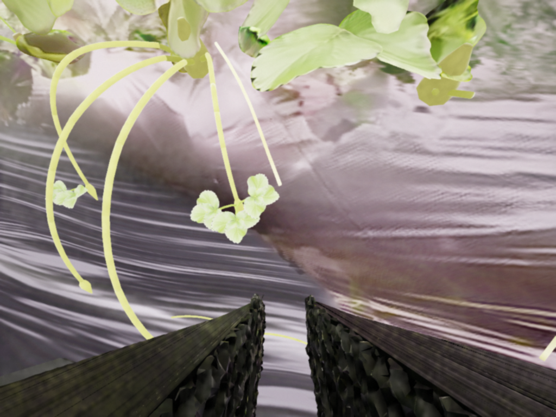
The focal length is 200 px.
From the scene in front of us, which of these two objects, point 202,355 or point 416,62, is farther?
point 416,62

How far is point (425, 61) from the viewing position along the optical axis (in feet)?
0.399

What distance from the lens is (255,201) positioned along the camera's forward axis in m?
0.132

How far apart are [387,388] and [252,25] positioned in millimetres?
212

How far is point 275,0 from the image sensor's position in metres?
0.140

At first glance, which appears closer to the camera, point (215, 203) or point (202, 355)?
point (202, 355)

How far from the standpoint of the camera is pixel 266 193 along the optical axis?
0.436 feet

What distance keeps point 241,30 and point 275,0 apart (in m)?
0.029

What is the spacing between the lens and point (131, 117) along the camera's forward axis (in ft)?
0.390

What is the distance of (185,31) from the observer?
0.526ft

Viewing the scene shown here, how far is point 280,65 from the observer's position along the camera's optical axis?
0.403 ft

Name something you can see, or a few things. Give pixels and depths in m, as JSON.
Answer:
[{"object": "green plant", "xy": [58, 74], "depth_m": 0.158}, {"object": "yellow green runner", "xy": [52, 225], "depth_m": 0.155}]

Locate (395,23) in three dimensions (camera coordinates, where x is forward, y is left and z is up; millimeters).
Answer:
(100, -58, 92)

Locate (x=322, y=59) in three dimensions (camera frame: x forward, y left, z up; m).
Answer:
(0.117, -0.026, 0.087)

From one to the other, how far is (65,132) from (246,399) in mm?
189

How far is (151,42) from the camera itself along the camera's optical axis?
0.167 metres

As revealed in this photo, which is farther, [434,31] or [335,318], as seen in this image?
[434,31]

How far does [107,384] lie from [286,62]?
0.492 feet
